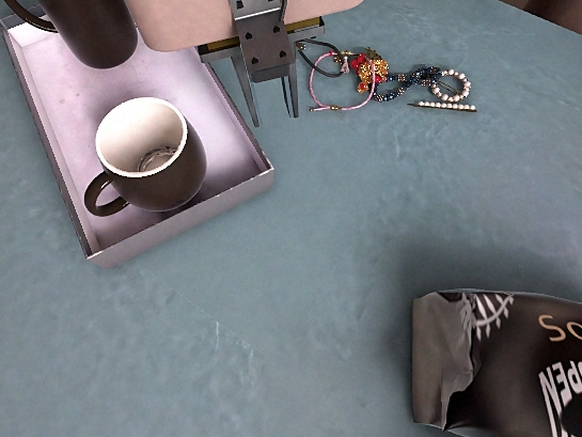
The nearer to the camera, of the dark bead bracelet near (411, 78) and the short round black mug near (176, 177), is the short round black mug.
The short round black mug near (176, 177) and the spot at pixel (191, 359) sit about 145 mm from each other.
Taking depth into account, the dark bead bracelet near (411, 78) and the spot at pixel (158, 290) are 316 mm apart.
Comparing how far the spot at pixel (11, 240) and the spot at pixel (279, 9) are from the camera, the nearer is the spot at pixel (279, 9).
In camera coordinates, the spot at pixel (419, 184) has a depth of 396 mm.
